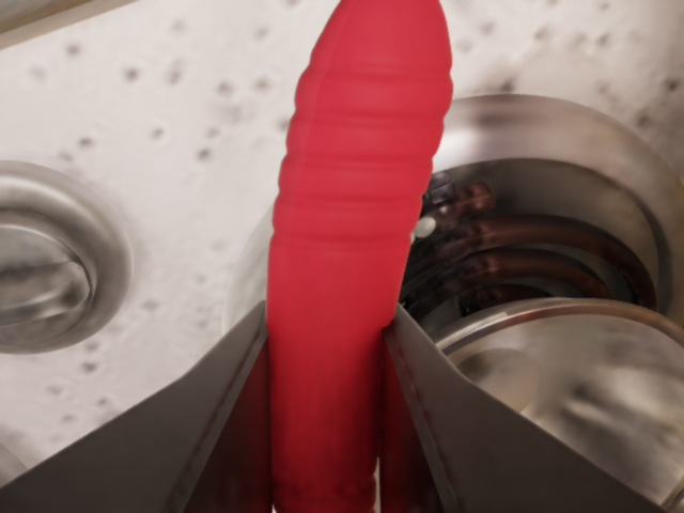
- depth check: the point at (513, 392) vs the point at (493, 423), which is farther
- The point at (513, 392).
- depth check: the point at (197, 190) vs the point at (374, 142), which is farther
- The point at (197, 190).
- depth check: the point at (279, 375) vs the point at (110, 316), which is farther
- The point at (110, 316).
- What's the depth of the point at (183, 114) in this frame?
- ~6.6 inches.
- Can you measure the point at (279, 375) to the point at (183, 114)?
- ~3.7 inches.
